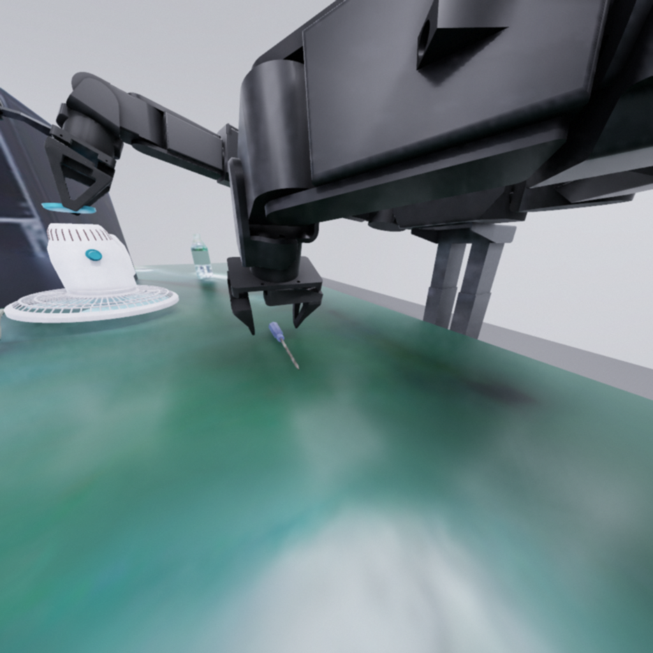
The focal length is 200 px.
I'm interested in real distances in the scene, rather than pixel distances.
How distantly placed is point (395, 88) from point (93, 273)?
0.51m

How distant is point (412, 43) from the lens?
7.6 centimetres

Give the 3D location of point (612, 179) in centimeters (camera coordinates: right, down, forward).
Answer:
(26.7, -13.7, 18.9)

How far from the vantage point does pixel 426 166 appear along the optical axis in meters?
0.09

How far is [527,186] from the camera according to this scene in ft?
0.37

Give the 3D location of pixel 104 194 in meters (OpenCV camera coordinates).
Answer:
(-0.423, -0.252, 0.384)

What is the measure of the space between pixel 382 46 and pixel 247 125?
78 millimetres

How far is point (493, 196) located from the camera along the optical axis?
36.0 cm

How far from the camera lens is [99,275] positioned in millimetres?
354

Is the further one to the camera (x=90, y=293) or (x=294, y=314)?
(x=90, y=293)

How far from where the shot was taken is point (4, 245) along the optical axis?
42.8 cm

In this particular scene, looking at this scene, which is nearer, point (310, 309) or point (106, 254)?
point (310, 309)

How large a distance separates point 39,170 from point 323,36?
30.31 inches

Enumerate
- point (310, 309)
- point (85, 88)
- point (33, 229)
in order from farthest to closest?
point (33, 229) > point (85, 88) > point (310, 309)

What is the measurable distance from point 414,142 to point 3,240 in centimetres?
80.1

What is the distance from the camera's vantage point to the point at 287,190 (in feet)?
0.39

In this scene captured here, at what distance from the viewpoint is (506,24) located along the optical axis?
6.4 centimetres
